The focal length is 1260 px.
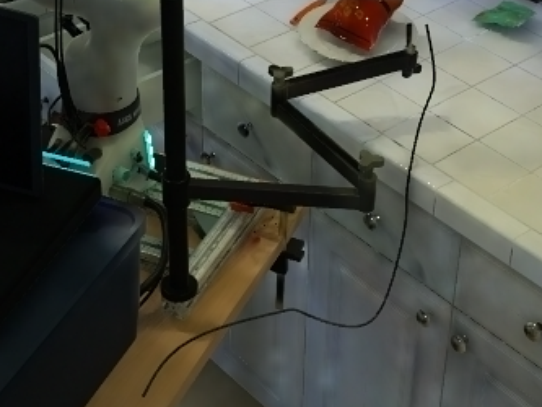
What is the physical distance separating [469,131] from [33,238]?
0.75 m

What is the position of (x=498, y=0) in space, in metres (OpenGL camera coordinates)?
(0.432, 0.384, -2.350)

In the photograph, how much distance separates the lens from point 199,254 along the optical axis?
1890mm

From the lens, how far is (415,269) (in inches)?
79.60

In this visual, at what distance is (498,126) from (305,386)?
71.9cm

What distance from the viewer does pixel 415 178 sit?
75.14 inches

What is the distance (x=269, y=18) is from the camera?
228.1 cm

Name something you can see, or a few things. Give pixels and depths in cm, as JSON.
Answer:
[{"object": "cabinet door", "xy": [347, 399], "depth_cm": 235.1}]

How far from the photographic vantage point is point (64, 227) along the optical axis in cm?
162.5

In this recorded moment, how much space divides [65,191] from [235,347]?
3.332 feet

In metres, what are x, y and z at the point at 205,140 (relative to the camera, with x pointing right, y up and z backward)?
(-0.122, 0.118, -2.382)

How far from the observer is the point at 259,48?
219.9 centimetres

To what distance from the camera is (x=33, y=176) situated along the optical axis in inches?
64.58

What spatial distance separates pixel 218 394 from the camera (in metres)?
2.80
